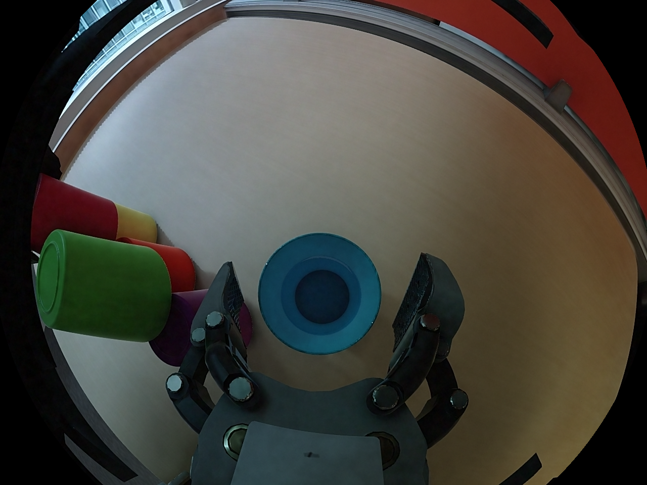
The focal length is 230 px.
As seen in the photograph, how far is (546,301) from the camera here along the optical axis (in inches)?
7.80

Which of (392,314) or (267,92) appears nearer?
(392,314)

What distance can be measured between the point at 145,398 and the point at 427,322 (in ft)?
1.073

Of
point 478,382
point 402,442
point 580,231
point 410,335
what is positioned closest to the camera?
point 402,442

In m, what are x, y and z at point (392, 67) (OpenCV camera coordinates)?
(0.122, -0.309, 0.307)

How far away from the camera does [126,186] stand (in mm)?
255

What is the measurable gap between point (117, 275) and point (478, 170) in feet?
1.242

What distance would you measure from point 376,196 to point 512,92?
438 mm

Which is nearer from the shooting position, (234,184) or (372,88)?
(234,184)

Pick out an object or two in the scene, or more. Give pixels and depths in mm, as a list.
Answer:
- green plastic cup (93, 303): 70 mm
- blue plastic cup (326, 300): 169 mm

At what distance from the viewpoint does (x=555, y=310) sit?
0.193 metres

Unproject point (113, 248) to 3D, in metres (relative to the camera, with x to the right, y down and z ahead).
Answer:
(-0.124, 0.004, 0.095)

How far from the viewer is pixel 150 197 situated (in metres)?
0.247

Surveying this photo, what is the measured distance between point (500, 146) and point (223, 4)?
86.2 cm

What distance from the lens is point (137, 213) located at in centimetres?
20.6

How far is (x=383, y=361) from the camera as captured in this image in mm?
194

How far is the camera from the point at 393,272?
0.710 ft

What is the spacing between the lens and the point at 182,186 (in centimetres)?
24.9
